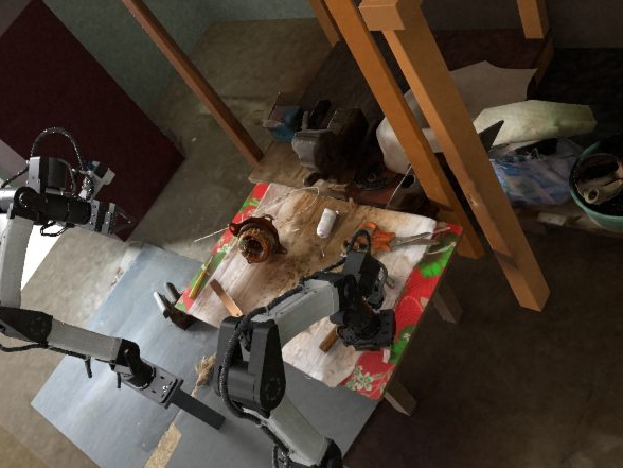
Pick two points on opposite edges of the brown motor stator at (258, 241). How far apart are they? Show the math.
Actual size: about 11.1 cm
Endpoints: (249, 217), (265, 259)
Size in pixels = sqrt((265 - 249)^2 + (259 - 217)^2) = 45 px
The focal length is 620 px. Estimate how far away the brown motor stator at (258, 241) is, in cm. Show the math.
Distance from the camera = focal length * actual size / size in pixels = 620 * 11.1 / 45 = 152.9 cm
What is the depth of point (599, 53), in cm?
160.4
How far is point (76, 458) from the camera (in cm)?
201.9
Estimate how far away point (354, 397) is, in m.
1.631
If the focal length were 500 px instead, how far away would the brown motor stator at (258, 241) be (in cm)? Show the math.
Distance from the camera = focal length * actual size / size in pixels = 500 * 11.1 / 45 = 123.3 cm
